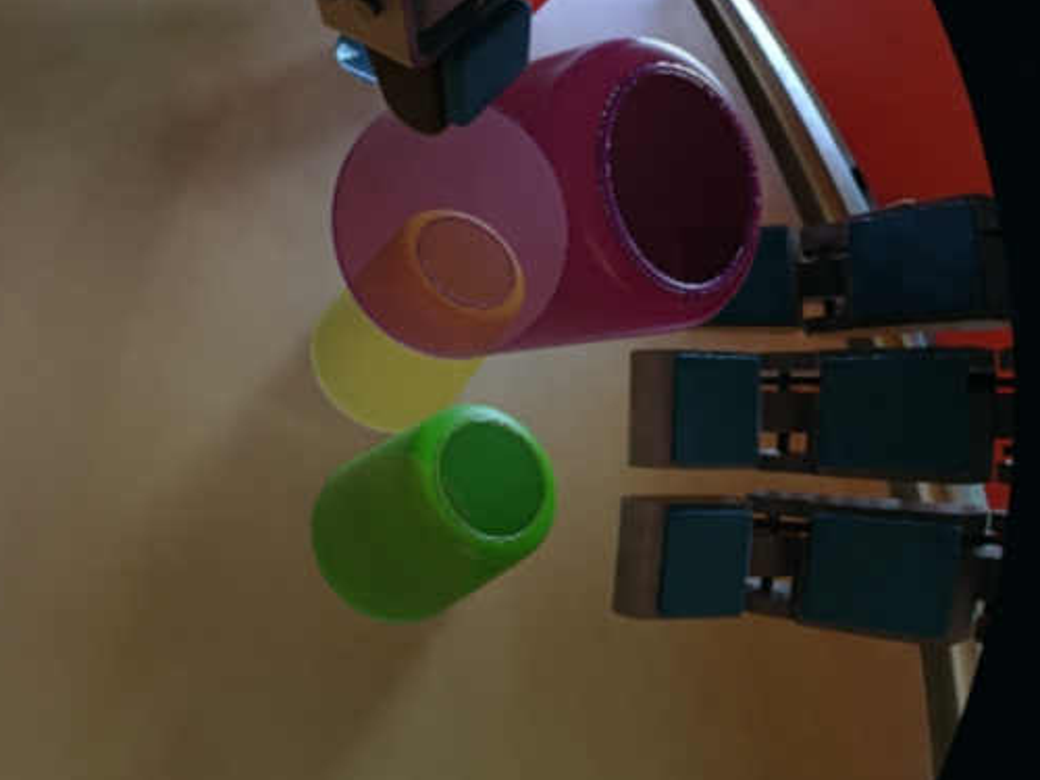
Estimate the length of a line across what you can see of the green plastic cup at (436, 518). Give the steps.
Physical span ≈ 6.1 cm
Endpoints: (391, 437), (476, 590)
Span in the image = √((476 - 391)² + (590 - 437)²) = 175 px
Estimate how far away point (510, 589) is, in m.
0.289
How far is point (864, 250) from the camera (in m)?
0.122
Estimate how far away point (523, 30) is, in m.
0.099
